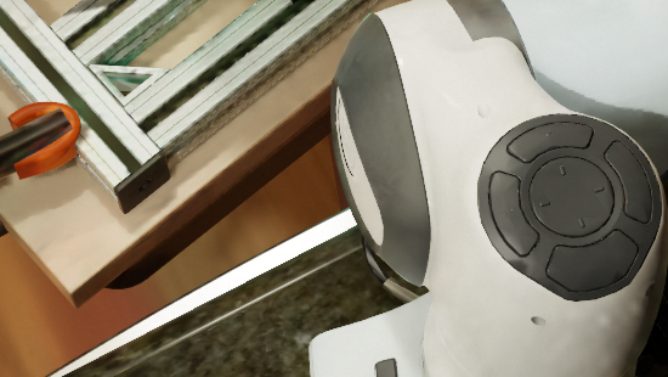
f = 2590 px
Operator: What's the distance from my viewpoint to the spot at pixel (x=261, y=273)? In centimeters, please. Answer in a sentence.
Robot: The camera is separated from the spot at pixel (x=261, y=273) by 148.2 cm.
Operator: Which sits further from the lens, the spot at pixel (x=592, y=105) or the spot at pixel (x=243, y=281)? Answer in a sentence.
Robot: Comparing how far the spot at pixel (x=243, y=281) and the spot at pixel (x=592, y=105) are from the camera, the farther is the spot at pixel (x=243, y=281).
Operator: What's the camera's distance to the spot at pixel (x=377, y=67)? In centimeters, please. Answer in a sentence.
Robot: The estimated depth of the spot at pixel (x=377, y=67) from the camera is 102.0 cm.
